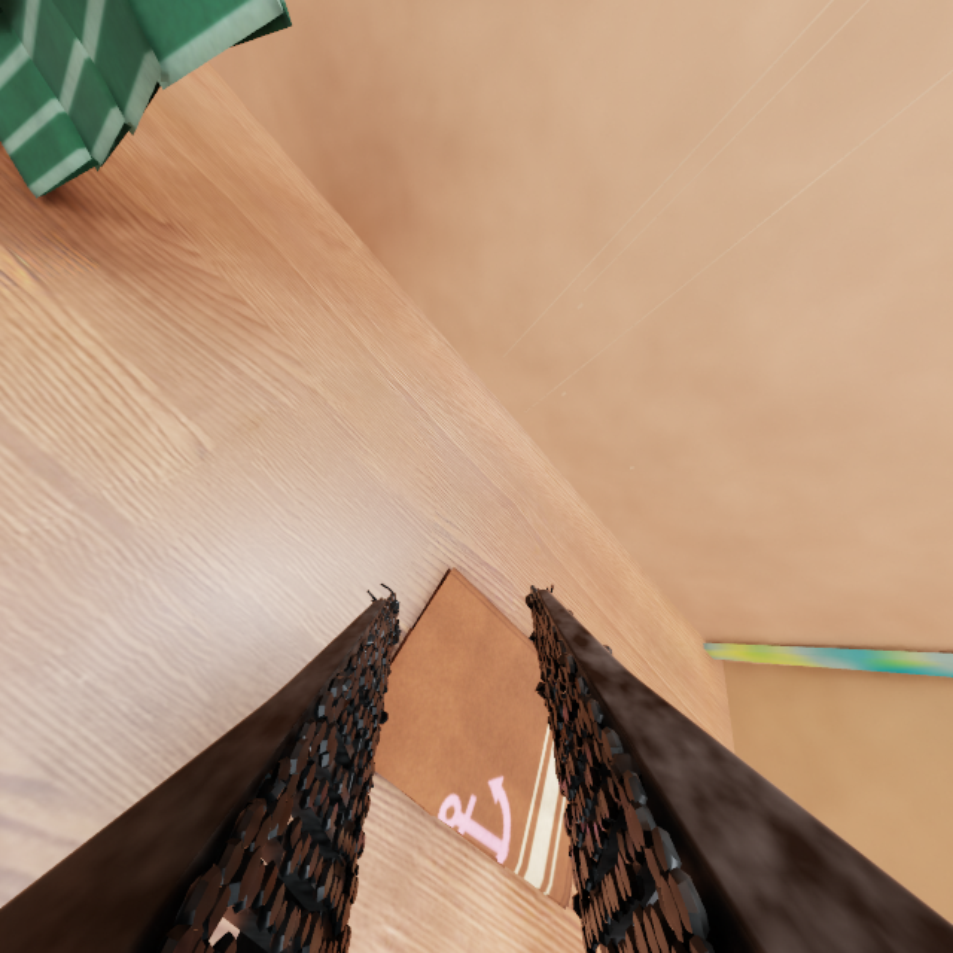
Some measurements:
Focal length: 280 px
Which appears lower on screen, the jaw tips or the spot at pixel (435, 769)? the spot at pixel (435, 769)
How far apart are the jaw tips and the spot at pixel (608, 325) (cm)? 40.6 centimetres
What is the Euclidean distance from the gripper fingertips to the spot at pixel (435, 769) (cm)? 23.6 centimetres
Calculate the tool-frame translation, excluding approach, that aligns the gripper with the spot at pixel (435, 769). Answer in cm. 2.7 centimetres to the left; 23.0 centimetres down
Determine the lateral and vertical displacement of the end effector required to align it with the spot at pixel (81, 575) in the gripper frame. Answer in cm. 23.5 centimetres to the left; 5.6 centimetres down
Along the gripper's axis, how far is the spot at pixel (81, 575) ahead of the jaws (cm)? 7.1 centimetres
